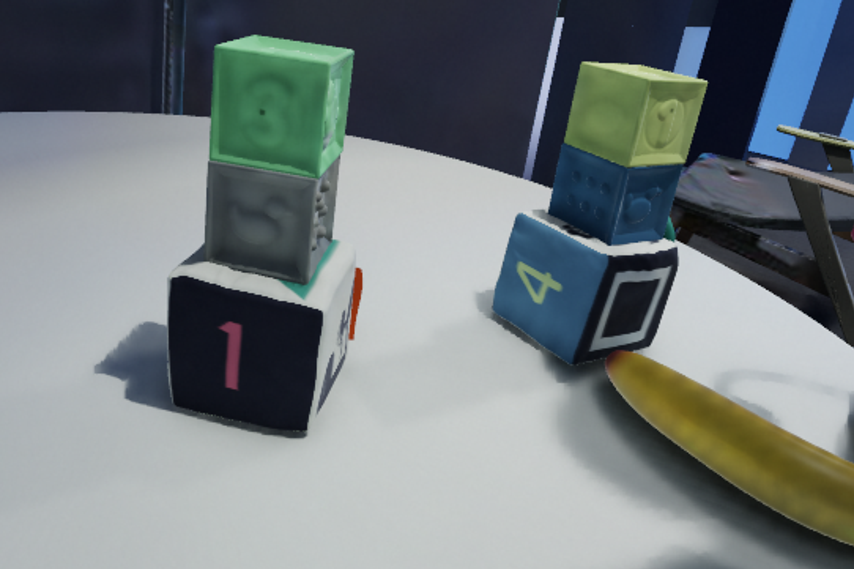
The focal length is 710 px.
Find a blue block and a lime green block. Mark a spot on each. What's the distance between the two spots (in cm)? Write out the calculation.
Blue block: at (594, 196), depth ≈ 45.0 cm
Lime green block: at (602, 117), depth ≈ 43.8 cm
Difference in the image plane ≈ 4.9 cm
Depth difference = 45.0 - 43.8 = 1.2 cm
Straight-line distance = sqrt(difference in the image plane^2 + depth difference^2) = sqrt(4.9^2 + 1.2^2) = 5.0 cm
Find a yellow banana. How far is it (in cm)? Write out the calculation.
Location: (779, 481)
Edge pixels: (757, 499), (789, 431)
Apparent size = sqrt((789 - 757)^2 + (499 - 431)^2) = 75 px
Physical size ≈ 3.6 cm
Distance = focal length * physical size / apparent size = 710 * 3.6 / 75 = 34.1 cm
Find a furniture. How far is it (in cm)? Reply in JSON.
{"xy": [810, 207], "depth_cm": 188.5}
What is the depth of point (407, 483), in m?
0.34
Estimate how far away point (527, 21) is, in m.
2.13
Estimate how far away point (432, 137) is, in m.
1.88
